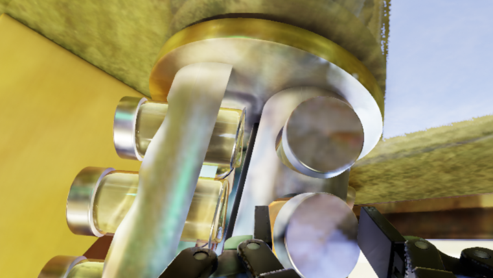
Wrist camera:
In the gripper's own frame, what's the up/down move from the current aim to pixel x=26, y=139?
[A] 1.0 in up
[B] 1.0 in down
A
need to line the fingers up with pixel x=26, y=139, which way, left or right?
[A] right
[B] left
B
